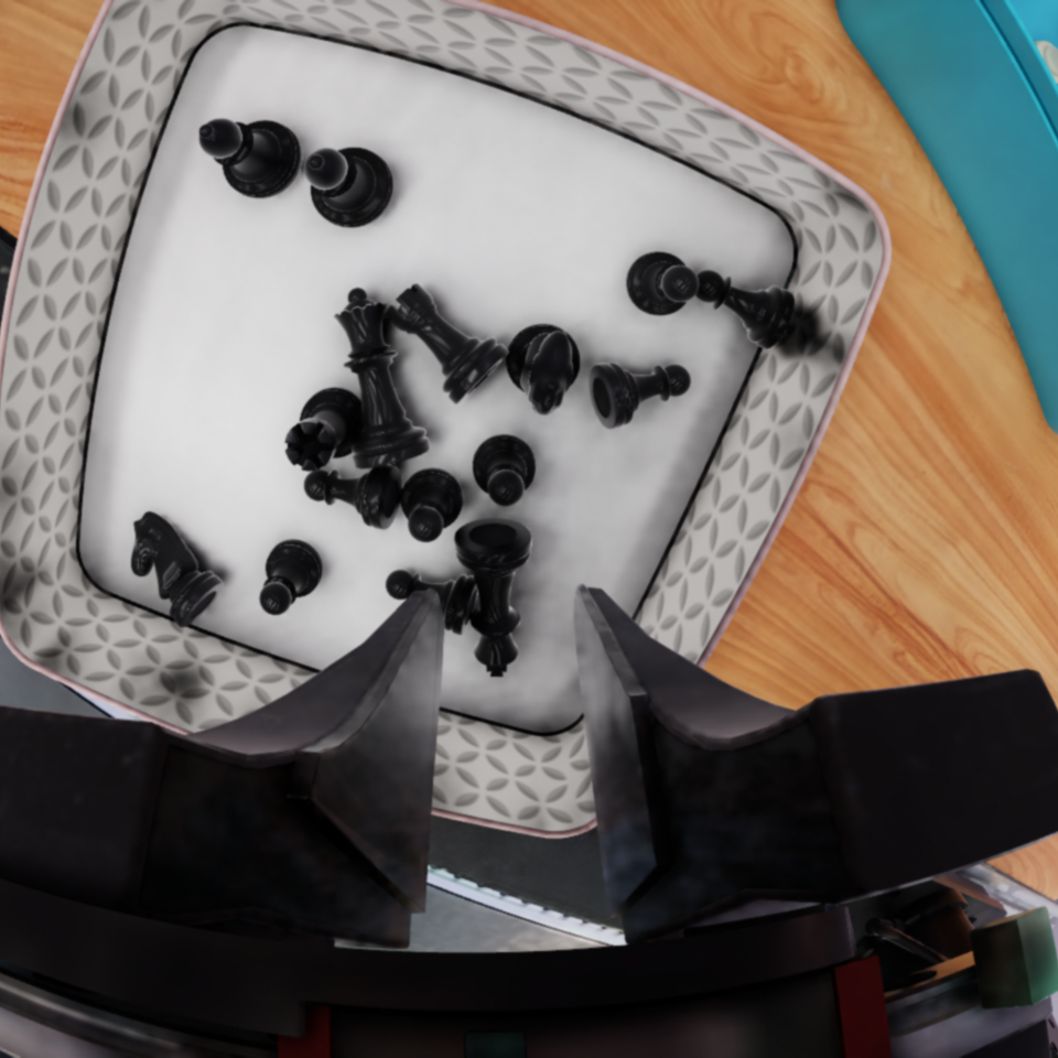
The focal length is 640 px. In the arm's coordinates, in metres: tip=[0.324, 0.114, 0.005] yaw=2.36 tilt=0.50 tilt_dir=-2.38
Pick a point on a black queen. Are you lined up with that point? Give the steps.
Black queen: at (374, 446)
Going straight down, the gripper lands at: (503, 563)
Offset right in the picture ~ -0.029 m
Offset up in the picture ~ 0.031 m
Picture right, in the arm's axes = (cos(yaw), sin(yaw)) = (cos(2.36), sin(2.36)) = (-0.710, 0.704)
Picture up, in the arm's axes = (-sin(yaw), cos(yaw)) = (-0.704, -0.710)
Move = offset right * picture right + offset up * picture up = -0.029 * (-0.710, 0.704) + 0.031 * (-0.704, -0.710) = (-0.001, -0.042) m
New position = tip + move = (0.324, 0.114) + (-0.001, -0.042) = (0.323, 0.072) m
Length of the move = sqrt((-0.001)**2 + (-0.042)**2) = 0.042 m
Lined up (within 0.02 m)? 0.042 >= 0.02, so no
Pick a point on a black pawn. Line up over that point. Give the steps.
Black pawn: at (376, 508)
Going straight down, the gripper lands at: (503, 563)
Offset right in the picture ~ -0.030 m
Offset up in the picture ~ 0.015 m
Picture right, in the arm's axes = (cos(yaw), sin(yaw)) = (cos(2.36), sin(2.36)) = (-0.710, 0.704)
Picture up, in the arm's axes = (-sin(yaw), cos(yaw)) = (-0.704, -0.710)
Move = offset right * picture right + offset up * picture up = -0.030 * (-0.710, 0.704) + 0.015 * (-0.704, -0.710) = (0.011, -0.032) m
New position = tip + move = (0.324, 0.114) + (0.011, -0.032) = (0.335, 0.082) m
Length of the move = sqrt(0.011**2 + (-0.032)**2) = 0.034 m
Lined up already (within 0.02 m)? 0.034 >= 0.02, so no
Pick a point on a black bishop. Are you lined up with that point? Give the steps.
Black bishop: at (365, 192)
Going straight down, the gripper lands at: (503, 563)
Offset right in the picture ~ -0.030 m
Offset up in the picture ~ 0.090 m
Picture right, in the arm's axes = (cos(yaw), sin(yaw)) = (cos(2.36), sin(2.36)) = (-0.710, 0.704)
Picture up, in the arm's axes = (-sin(yaw), cos(yaw)) = (-0.704, -0.710)
Move = offset right * picture right + offset up * picture up = -0.030 * (-0.710, 0.704) + 0.090 * (-0.704, -0.710) = (-0.042, -0.085) m
New position = tip + move = (0.324, 0.114) + (-0.042, -0.085) = (0.282, 0.029) m
Length of the move = sqrt((-0.042)**2 + (-0.085)**2) = 0.095 m
Lined up (within 0.02 m)? 0.095 >= 0.02, so no
